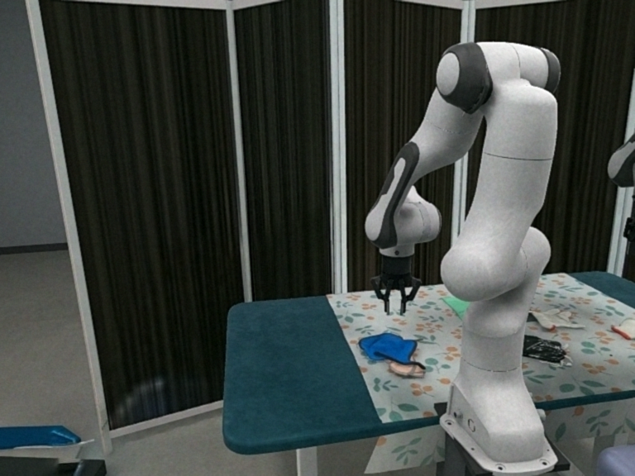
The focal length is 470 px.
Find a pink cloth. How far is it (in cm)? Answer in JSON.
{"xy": [405, 372], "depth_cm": 110.5}
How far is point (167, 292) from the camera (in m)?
1.920
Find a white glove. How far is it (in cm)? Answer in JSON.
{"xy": [546, 321], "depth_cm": 134.5}
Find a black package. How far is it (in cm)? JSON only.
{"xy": [545, 351], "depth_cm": 118.4}
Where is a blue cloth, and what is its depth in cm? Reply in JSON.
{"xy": [374, 350], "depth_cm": 121.5}
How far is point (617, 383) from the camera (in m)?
1.061
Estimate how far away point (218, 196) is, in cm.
192.2
